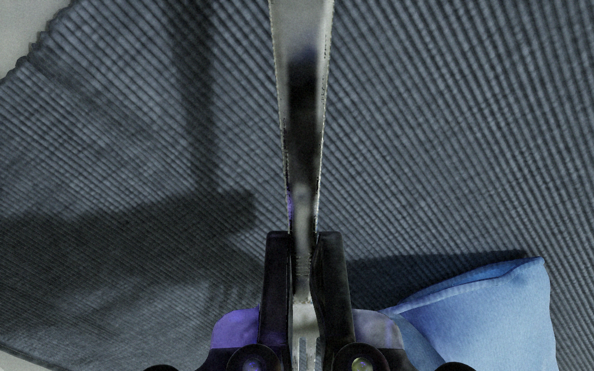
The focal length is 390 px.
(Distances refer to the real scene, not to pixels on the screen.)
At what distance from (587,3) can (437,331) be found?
0.112m

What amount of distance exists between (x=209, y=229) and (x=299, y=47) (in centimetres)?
10.7

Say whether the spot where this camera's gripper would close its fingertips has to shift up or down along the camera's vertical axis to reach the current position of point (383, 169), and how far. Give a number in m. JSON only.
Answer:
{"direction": "up", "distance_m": 0.027}

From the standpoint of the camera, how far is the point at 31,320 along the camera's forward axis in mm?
220

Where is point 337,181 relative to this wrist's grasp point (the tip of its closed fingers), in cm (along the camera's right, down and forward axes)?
(1.4, -2.3, 2.7)

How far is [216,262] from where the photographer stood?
7.25 inches

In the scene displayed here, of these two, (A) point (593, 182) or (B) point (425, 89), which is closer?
(B) point (425, 89)

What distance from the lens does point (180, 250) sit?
0.590ft

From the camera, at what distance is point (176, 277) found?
19.2cm

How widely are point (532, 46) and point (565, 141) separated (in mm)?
41

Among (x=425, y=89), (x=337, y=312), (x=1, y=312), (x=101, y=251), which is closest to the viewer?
(x=337, y=312)

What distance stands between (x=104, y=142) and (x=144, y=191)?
25mm

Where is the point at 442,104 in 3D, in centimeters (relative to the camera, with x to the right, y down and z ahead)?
(4.8, -2.7, 13.1)

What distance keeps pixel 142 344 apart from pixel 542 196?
22.3 centimetres

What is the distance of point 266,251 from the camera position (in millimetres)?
113

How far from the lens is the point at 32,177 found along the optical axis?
0.509 feet

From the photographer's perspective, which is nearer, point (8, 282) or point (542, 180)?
point (542, 180)

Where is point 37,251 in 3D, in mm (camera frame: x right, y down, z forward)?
(-120, 31, 182)

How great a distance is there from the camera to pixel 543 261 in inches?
6.58

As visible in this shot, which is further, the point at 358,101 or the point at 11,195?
the point at 11,195

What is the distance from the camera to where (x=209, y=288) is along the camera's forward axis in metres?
0.197

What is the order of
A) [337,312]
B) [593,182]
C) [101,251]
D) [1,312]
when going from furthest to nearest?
[1,312], [101,251], [593,182], [337,312]

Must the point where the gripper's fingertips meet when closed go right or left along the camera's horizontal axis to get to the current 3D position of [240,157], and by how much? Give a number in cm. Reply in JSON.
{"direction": "left", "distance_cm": 2.3}

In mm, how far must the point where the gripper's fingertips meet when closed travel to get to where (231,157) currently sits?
45

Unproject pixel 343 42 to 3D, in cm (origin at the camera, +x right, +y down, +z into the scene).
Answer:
(1.4, -4.3, 11.9)

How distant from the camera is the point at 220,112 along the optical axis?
13.4 centimetres

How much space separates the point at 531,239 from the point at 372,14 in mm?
122
